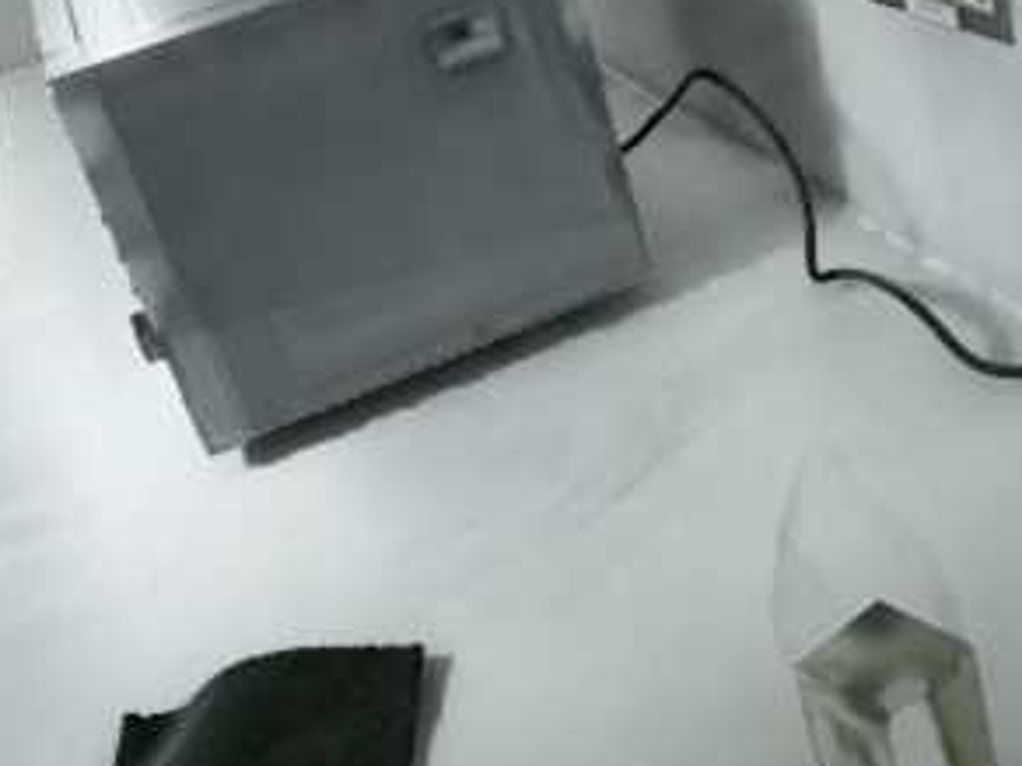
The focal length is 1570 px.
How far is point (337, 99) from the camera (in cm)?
87.4
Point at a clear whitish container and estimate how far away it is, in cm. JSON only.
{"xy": [869, 687], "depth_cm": 44.4}
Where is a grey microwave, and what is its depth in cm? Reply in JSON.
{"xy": [425, 131], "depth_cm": 89.9}
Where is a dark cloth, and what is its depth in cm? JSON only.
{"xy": [264, 732], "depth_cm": 66.1}
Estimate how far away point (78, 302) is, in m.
1.256
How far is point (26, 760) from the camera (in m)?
0.729
